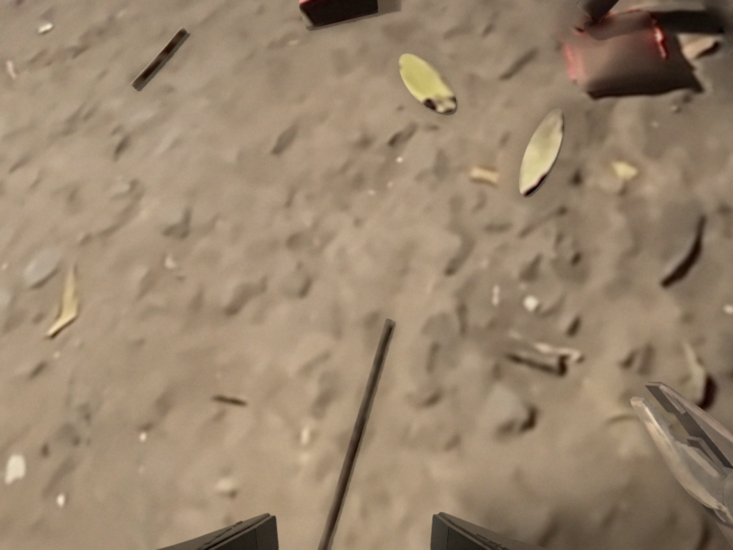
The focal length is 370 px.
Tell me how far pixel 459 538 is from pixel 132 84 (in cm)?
33.2

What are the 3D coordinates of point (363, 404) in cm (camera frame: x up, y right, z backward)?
(-6.7, -0.1, -19.2)

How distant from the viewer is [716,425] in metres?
0.162

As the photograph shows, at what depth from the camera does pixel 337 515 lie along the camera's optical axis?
0.590 feet

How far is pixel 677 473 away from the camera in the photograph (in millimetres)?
162

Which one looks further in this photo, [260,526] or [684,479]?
[684,479]

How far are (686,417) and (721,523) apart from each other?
0.043 meters

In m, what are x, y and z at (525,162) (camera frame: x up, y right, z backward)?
(0.067, 0.095, -0.222)

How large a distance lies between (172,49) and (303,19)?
0.103m

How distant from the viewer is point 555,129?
0.226 m

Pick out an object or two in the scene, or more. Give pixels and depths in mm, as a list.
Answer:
- yellow leaf (429, 89): 244 mm
- thin brown rod (355, 436): 188 mm
- small dry twig (180, 33): 280 mm

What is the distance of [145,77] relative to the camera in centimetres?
27.3

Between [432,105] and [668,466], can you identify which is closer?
[668,466]

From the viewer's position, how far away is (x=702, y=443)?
0.541 ft

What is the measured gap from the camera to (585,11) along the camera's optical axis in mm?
229

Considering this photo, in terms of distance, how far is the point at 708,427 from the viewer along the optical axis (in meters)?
0.162

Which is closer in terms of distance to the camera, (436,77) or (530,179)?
(530,179)
